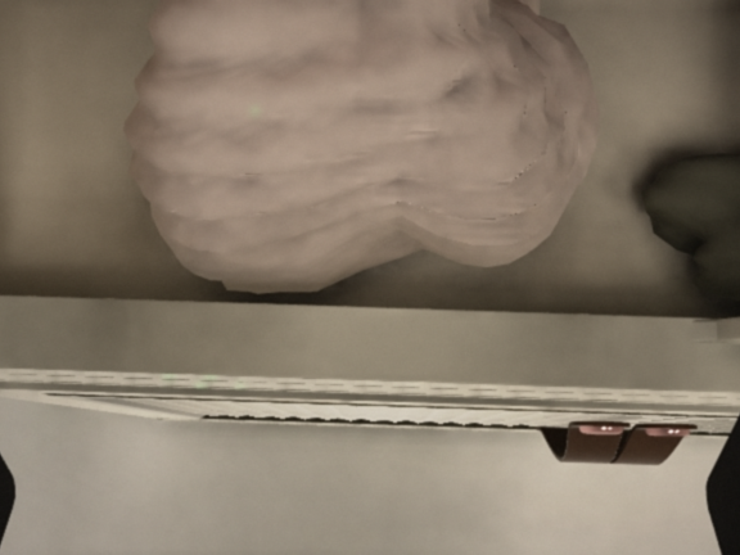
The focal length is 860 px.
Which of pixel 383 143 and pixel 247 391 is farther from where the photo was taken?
pixel 247 391

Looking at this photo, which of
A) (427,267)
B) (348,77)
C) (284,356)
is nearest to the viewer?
(348,77)

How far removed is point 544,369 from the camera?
196mm

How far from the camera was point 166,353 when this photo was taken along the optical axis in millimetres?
198

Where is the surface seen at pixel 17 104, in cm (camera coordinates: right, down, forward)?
(-10.2, -5.0, 25.0)

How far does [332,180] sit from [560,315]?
0.210ft

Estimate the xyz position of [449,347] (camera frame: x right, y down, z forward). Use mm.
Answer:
(18, 16, 197)

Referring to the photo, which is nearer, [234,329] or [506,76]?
[506,76]

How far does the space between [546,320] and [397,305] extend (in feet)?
0.167

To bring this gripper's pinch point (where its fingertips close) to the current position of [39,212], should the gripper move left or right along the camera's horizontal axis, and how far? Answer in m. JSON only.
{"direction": "left", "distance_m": 0.092}

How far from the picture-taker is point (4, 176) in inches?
9.67

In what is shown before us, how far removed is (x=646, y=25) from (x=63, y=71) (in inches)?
6.72

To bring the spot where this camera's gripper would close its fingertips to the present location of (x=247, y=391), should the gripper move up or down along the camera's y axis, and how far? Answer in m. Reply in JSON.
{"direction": "down", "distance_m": 0.022}

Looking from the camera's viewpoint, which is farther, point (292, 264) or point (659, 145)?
point (659, 145)

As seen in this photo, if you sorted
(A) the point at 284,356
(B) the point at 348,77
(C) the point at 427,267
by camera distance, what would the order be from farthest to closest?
(C) the point at 427,267 > (A) the point at 284,356 > (B) the point at 348,77

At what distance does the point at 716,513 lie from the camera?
10.5cm

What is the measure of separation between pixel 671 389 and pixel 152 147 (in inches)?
4.92

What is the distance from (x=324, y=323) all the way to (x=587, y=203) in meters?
0.089

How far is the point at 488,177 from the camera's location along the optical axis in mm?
173

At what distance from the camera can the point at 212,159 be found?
0.167 metres

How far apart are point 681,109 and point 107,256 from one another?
0.168 meters

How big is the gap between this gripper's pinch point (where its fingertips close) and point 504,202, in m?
0.077

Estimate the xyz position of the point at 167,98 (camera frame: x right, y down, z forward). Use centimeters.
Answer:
(-3.9, -3.4, 16.5)

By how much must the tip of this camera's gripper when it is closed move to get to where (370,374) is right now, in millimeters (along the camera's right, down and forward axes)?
(1, 12, 85)

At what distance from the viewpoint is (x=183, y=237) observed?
7.33 inches

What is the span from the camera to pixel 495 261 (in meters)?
0.207

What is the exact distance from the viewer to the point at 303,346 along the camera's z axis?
198mm
